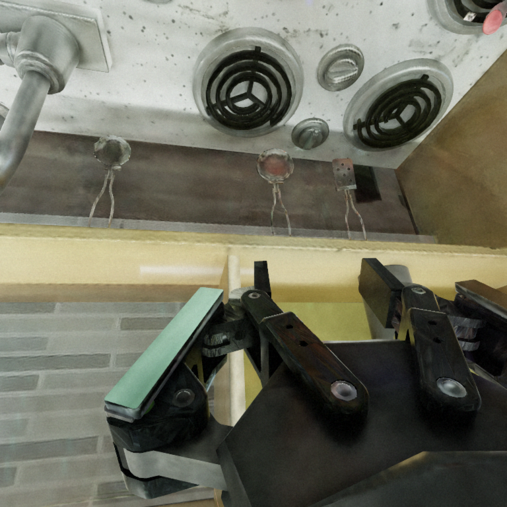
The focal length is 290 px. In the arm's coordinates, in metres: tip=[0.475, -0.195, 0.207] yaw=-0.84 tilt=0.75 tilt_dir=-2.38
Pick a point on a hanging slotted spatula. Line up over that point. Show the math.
Hanging slotted spatula: pixel (344, 185)
Where the gripper would land: (272, 14)
Offset right in the image ≈ 0.094 m
Offset up in the image ≈ -0.153 m
Image right, in the arm's axes = (cos(yaw), sin(yaw)) = (cos(-0.84), sin(-0.84)) = (0.667, -0.745)
Image up, in the arm's axes = (-sin(yaw), cos(yaw)) = (0.745, 0.667)
Move = offset right × image right + offset up × image up = 0.094 × (0.667, -0.745) + (-0.153) × (0.745, 0.667) = (-0.051, -0.172) m
New position = tip + move = (0.475, -0.195) + (-0.051, -0.172) = (0.424, -0.367) m
Length of the move = √((-0.051)² + (-0.172)²) = 0.179 m
Already lined up (within 0.02 m)? 0.179 ≥ 0.02, so no
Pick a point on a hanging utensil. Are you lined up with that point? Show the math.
Hanging utensil: pixel (273, 169)
Where the gripper would land: (272, 14)
Offset right in the image ≈ 0.000 m
Offset up in the image ≈ -0.135 m
Image right, in the arm's axes = (cos(yaw), sin(yaw)) = (cos(-0.84), sin(-0.84)) = (0.667, -0.745)
Image up, in the arm's axes = (-sin(yaw), cos(yaw)) = (0.745, 0.667)
Move = offset right × image right + offset up × image up = 0.000 × (0.667, -0.745) + (-0.135) × (0.745, 0.667) = (-0.101, -0.090) m
New position = tip + move = (0.475, -0.195) + (-0.101, -0.090) = (0.374, -0.285) m
Length of the move = √((-0.101)² + (-0.090)²) = 0.135 m
Lined up (within 0.02 m)? 0.135 ≥ 0.02, so no
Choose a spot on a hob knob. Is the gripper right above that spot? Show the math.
Hob knob: pixel (337, 74)
Where the gripper would land: (272, 14)
Offset right in the image ≈ 0.075 m
Offset up in the image ≈ -0.055 m
Image right, in the arm's axes = (cos(yaw), sin(yaw)) = (cos(-0.84), sin(-0.84)) = (0.667, -0.745)
Image up, in the arm's axes = (-sin(yaw), cos(yaw)) = (0.745, 0.667)
Move = offset right × image right + offset up × image up = 0.075 × (0.667, -0.745) + (-0.055) × (0.745, 0.667) = (0.009, -0.093) m
New position = tip + move = (0.475, -0.195) + (0.009, -0.093) = (0.484, -0.288) m
Length of the move = √(0.009² + (-0.093)²) = 0.093 m
Lined up (within 0.02 m)? 0.093 ≥ 0.02, so no
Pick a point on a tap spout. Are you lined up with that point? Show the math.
Tap spout: pixel (15, 140)
Where the gripper would land: (272, 14)
Offset right in the image ≈ -0.208 m
Offset up in the image ≈ 0.000 m
Image right, in the arm's axes = (cos(yaw), sin(yaw)) = (cos(-0.84), sin(-0.84)) = (0.667, -0.745)
Image up, in the arm's axes = (-sin(yaw), cos(yaw)) = (0.745, 0.667)
Move = offset right × image right + offset up × image up = -0.208 × (0.667, -0.745) + 0.000 × (0.745, 0.667) = (-0.139, 0.155) m
New position = tip + move = (0.475, -0.195) + (-0.139, 0.155) = (0.336, -0.040) m
Length of the move = √((-0.139)² + 0.155²) = 0.208 m
Lined up (within 0.02 m)? 0.208 ≥ 0.02, so no
